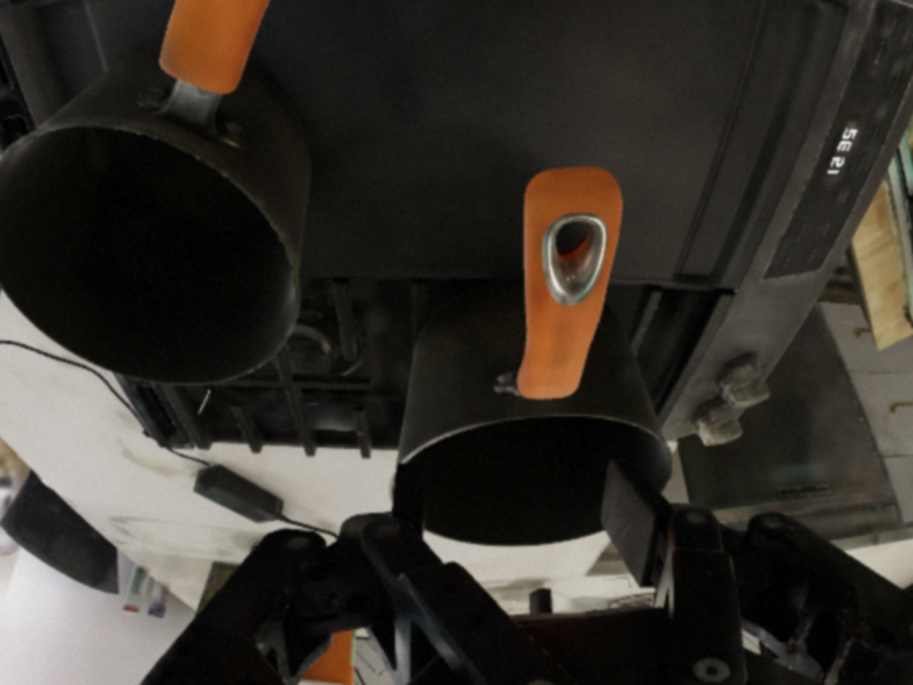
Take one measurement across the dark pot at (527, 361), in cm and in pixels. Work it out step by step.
True size ≈ 15.1 cm
Edge pixels: (408, 385), (629, 341)
Apparent size = sqrt((629 - 408)^2 + (385 - 341)^2) = 225 px
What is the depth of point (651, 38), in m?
0.259
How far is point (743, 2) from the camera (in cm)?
23.3
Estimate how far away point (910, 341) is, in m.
1.352
